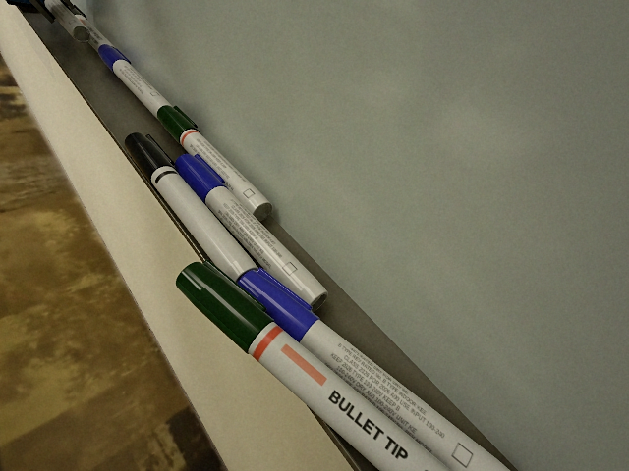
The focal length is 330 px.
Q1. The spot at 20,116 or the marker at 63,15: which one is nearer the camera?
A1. the marker at 63,15

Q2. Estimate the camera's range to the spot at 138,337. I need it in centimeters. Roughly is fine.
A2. 96 cm

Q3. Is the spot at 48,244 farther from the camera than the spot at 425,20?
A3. yes

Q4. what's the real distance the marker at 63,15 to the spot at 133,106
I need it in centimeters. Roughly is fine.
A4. 15 cm

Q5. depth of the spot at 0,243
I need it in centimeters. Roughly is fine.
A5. 108 cm

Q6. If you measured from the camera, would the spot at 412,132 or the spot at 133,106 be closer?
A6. the spot at 412,132

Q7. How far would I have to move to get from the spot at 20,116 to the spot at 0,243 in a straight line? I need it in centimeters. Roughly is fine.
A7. 88 cm

